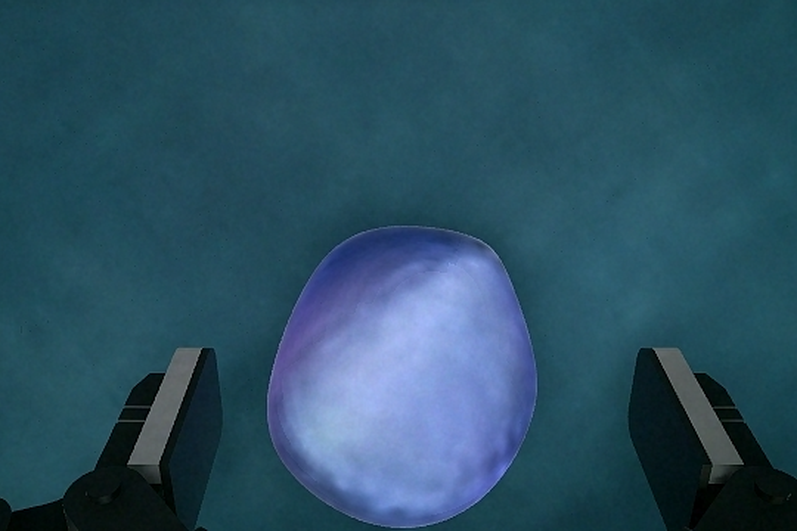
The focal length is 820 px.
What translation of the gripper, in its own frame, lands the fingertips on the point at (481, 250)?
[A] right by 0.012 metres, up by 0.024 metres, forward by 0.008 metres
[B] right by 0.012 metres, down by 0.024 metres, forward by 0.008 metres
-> A
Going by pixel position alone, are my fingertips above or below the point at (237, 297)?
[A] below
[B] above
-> A
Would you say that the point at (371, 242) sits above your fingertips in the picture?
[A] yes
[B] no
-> A
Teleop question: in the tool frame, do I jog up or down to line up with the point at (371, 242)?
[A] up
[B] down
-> A
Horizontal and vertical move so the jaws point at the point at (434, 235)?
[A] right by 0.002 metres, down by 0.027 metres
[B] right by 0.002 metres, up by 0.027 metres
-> B
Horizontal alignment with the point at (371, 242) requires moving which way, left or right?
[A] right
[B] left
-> B
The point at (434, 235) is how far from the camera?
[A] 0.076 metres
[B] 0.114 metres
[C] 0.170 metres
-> C
